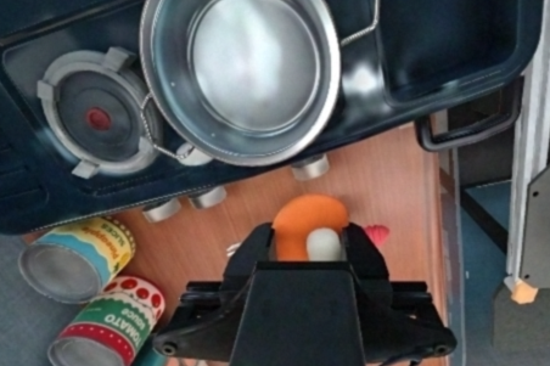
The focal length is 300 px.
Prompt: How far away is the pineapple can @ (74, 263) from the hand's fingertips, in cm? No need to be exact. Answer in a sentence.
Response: The gap from the gripper tips to the pineapple can @ (74, 263) is around 22 centimeters.

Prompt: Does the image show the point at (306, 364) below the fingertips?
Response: Yes.

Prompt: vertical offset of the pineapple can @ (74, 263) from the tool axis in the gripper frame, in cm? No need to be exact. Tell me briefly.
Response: Go 7 centimeters down.

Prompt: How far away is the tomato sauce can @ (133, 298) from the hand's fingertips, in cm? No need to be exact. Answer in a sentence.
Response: The gap from the gripper tips to the tomato sauce can @ (133, 298) is around 23 centimeters.

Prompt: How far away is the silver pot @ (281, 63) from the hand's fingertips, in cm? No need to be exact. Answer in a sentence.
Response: The gap from the gripper tips to the silver pot @ (281, 63) is around 10 centimeters.

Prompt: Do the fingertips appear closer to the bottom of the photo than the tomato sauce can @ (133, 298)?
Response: No.

